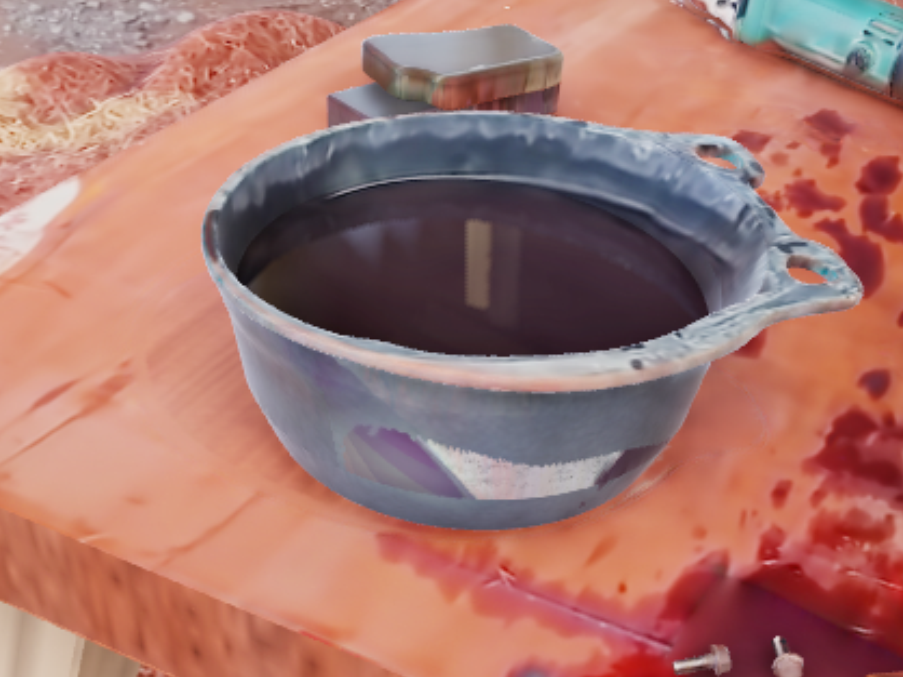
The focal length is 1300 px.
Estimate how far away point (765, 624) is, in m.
0.531
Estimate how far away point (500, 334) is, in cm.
54.8
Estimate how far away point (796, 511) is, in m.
0.588
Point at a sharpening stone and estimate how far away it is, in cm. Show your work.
Pixel: (437, 85)
Edge pixels: (369, 76), (563, 59)
Size in pixels = sqrt((563 - 369)**2 + (76 - 59)**2) = 195 px
Real size ~ 12.2 cm
Depth = focal length * real size / size in pixels = 1300 * 12.2 / 195 = 81.3 cm
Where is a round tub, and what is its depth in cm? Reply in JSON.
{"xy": [543, 310], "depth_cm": 56.6}
